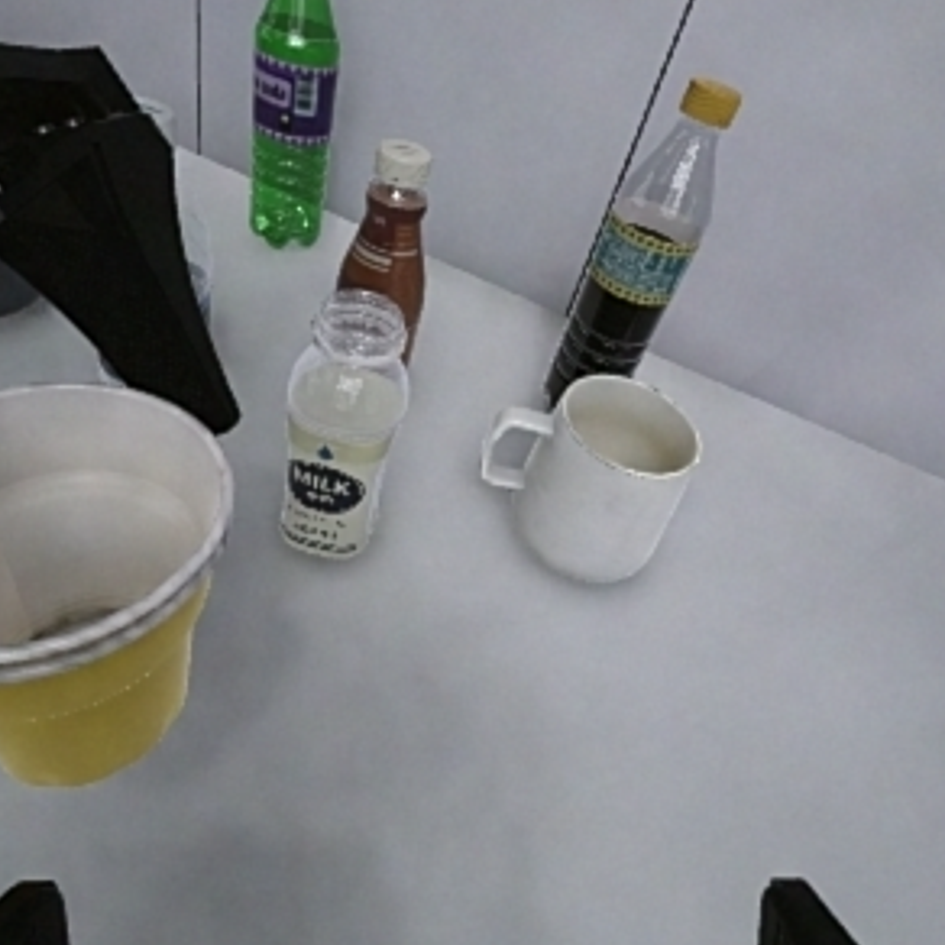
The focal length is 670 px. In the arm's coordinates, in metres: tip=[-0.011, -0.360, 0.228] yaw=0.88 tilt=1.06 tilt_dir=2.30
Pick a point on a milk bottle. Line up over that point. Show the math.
Milk bottle: at (331, 496)
Spot straight below the gripper: below the picture
Error right in the picture ≈ -0.038 m
Error up in the picture ≈ 0.190 m
Picture right, in the arm's axes = (cos(yaw), sin(yaw)) = (cos(0.88), sin(0.88)) = (0.637, 0.771)
Picture up, in the arm's axes = (-sin(yaw), cos(yaw)) = (-0.771, 0.637)
Move = error right × picture right + error up × picture up = -0.038 × (0.637, 0.771) + 0.190 × (-0.771, 0.637) = (-0.171, 0.092) m
New position = tip + move = (-0.011, -0.360) + (-0.171, 0.092) = (-0.182, -0.268) m
Distance to move = √((-0.171)² + 0.092²) = 0.194 m
Already lined up (within 0.02 m)? 0.194 ≥ 0.02, so no
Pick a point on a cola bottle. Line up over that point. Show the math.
Cola bottle: at (658, 234)
Spot straight below the gripper: below the picture
Error right in the picture ≈ 0.112 m
Error up in the picture ≈ 0.335 m
Picture right, in the arm's axes = (cos(yaw), sin(yaw)) = (cos(0.88), sin(0.88)) = (0.637, 0.771)
Picture up, in the arm's axes = (-sin(yaw), cos(yaw)) = (-0.771, 0.637)
Move = error right × picture right + error up × picture up = 0.112 × (0.637, 0.771) + 0.335 × (-0.771, 0.637) = (-0.187, 0.300) m
New position = tip + move = (-0.011, -0.360) + (-0.187, 0.300) = (-0.198, -0.060) m
Distance to move = √((-0.187)² + 0.300²) = 0.354 m
Already lined up (within 0.02 m)? 0.354 ≥ 0.02, so no
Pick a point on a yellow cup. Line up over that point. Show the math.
Yellow cup: at (17, 600)
Spot straight below the gripper: below the picture
Error right in the picture ≈ -0.107 m
Error up in the picture ≈ 0.079 m
Picture right, in the arm's axes = (cos(yaw), sin(yaw)) = (cos(0.88), sin(0.88)) = (0.637, 0.771)
Picture up, in the arm's axes = (-sin(yaw), cos(yaw)) = (-0.771, 0.637)
Move = error right × picture right + error up × picture up = -0.107 × (0.637, 0.771) + 0.079 × (-0.771, 0.637) = (-0.129, -0.032) m
New position = tip + move = (-0.011, -0.360) + (-0.129, -0.032) = (-0.140, -0.392) m
Distance to move = √((-0.129)² + (-0.032)²) = 0.133 m
Already lined up (within 0.02 m)? 0.133 ≥ 0.02, so no
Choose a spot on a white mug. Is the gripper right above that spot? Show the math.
White mug: at (577, 500)
Spot straight below the gripper: below the picture
Error right in the picture ≈ 0.088 m
Error up in the picture ≈ 0.213 m
Picture right, in the arm's axes = (cos(yaw), sin(yaw)) = (cos(0.88), sin(0.88)) = (0.637, 0.771)
Picture up, in the arm's axes = (-sin(yaw), cos(yaw)) = (-0.771, 0.637)
Move = error right × picture right + error up × picture up = 0.088 × (0.637, 0.771) + 0.213 × (-0.771, 0.637) = (-0.108, 0.204) m
New position = tip + move = (-0.011, -0.360) + (-0.108, 0.204) = (-0.119, -0.156) m
Distance to move = √((-0.108)² + 0.204²) = 0.231 m
Lined up (within 0.02 m)? 0.231 ≥ 0.02, so no
